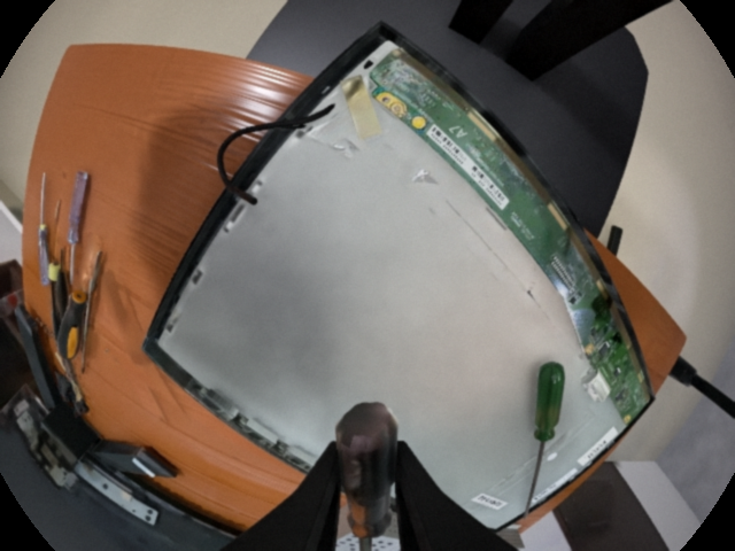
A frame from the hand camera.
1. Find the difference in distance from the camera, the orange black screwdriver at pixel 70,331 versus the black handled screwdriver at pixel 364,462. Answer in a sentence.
With the black handled screwdriver at pixel 364,462 set to zero depth, the orange black screwdriver at pixel 70,331 sits at 67 mm.
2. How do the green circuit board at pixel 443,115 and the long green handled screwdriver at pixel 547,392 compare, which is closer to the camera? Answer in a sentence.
The nearer to the camera, of the green circuit board at pixel 443,115 and the long green handled screwdriver at pixel 547,392, is the green circuit board.
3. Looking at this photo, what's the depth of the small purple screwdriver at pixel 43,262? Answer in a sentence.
Along the camera's viewing axis, the small purple screwdriver at pixel 43,262 is 139 mm out.
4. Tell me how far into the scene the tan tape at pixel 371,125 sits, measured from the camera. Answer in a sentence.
In this image, the depth of the tan tape at pixel 371,125 is roughly 113 mm.
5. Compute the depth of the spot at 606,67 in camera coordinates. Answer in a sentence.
Measured from the camera, the spot at 606,67 is 282 mm away.
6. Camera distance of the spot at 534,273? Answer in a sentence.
The spot at 534,273 lies at roughly 132 mm from the camera.
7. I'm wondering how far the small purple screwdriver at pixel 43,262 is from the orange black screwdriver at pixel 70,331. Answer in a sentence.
distance from the orange black screwdriver at pixel 70,331 to the small purple screwdriver at pixel 43,262 is roughly 79 mm
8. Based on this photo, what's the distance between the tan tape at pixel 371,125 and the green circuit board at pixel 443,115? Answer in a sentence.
The Euclidean distance from the tan tape at pixel 371,125 to the green circuit board at pixel 443,115 measures 33 mm.
